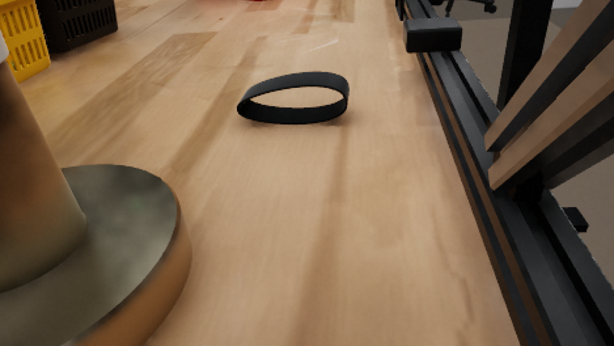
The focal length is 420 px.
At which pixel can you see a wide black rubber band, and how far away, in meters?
(300, 114), 0.238 meters

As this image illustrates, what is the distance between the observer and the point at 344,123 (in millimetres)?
227

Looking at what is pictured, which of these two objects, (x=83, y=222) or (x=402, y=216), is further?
(x=402, y=216)

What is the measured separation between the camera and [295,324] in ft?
0.408

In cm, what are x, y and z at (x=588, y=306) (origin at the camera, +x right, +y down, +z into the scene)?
(6.8, 3.2, 10.0)

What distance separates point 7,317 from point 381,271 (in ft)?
0.349

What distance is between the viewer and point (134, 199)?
15.2cm

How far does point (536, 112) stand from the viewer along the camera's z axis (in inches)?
4.21

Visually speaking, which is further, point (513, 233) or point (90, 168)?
point (90, 168)

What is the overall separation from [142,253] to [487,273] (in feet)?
0.354

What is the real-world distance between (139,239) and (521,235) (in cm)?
11.5

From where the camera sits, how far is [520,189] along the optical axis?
0.127m

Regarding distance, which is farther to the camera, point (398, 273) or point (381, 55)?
point (381, 55)

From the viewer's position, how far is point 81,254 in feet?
0.425

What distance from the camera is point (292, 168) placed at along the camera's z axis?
0.640 feet

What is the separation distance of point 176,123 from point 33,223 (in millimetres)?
135

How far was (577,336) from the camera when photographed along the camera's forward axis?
0.297 ft

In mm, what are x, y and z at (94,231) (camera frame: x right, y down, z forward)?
(-69, 19, 139)
